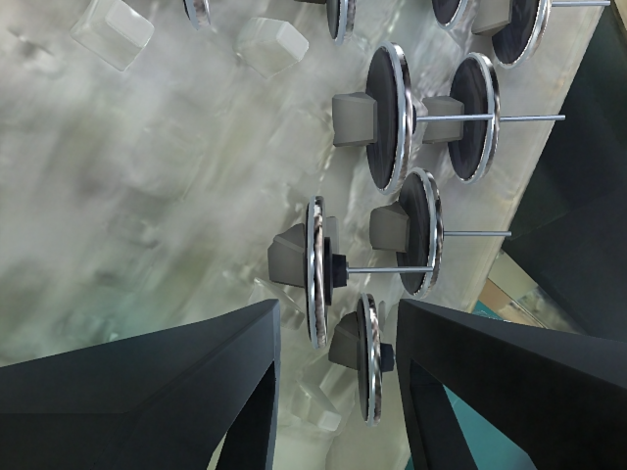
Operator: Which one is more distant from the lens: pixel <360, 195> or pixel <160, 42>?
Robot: Pixel <360, 195>.
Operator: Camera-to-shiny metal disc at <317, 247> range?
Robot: 110 millimetres.
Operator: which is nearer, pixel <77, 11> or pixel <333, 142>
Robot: Pixel <77, 11>.
